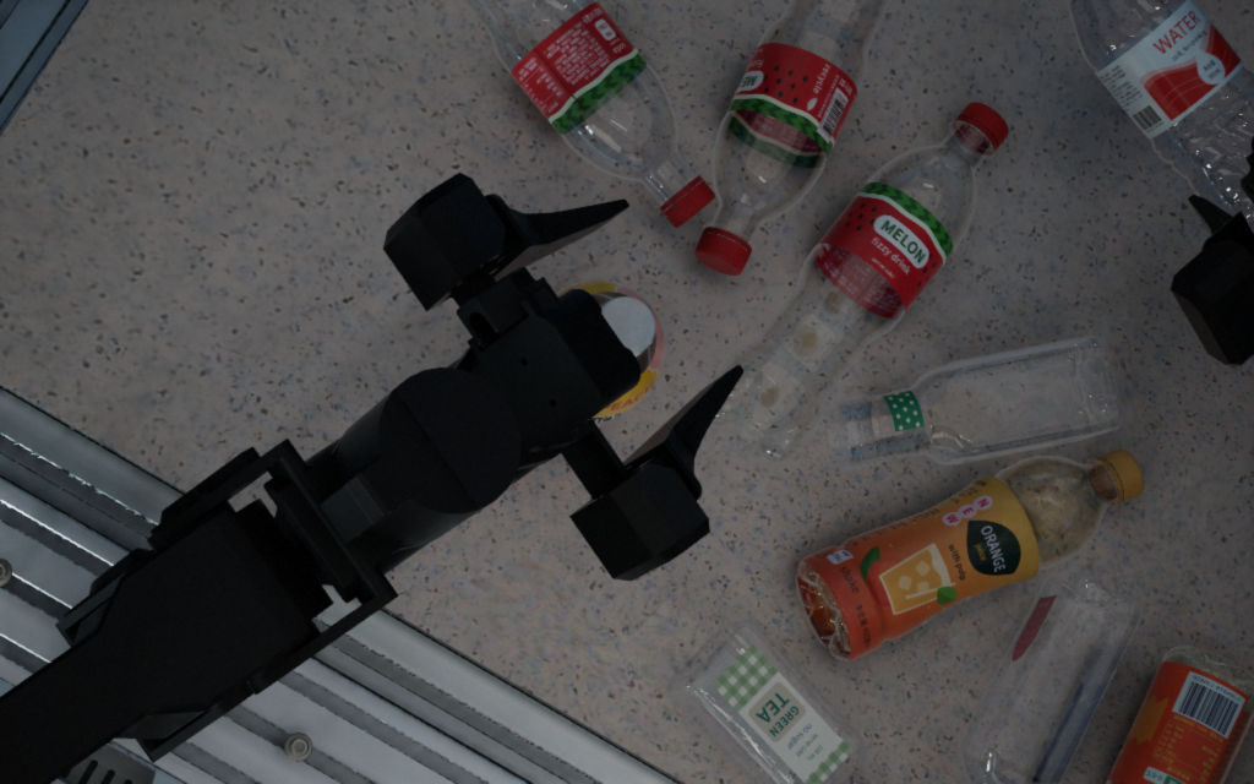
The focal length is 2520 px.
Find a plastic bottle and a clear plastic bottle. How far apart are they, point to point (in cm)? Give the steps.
Plastic bottle: at (863, 603), depth ≈ 135.8 cm
Clear plastic bottle: at (1036, 709), depth ≈ 138.1 cm
Difference in the image plane ≈ 11.4 cm
Depth difference = 138.1 - 135.8 = 2.3 cm
Straight-line distance = √(difference in the image plane² + depth difference²) = √(11.4² + 2.3²) = 11.6 cm
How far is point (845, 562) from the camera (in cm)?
136.6
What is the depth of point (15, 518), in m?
1.335
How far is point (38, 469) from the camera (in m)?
1.354
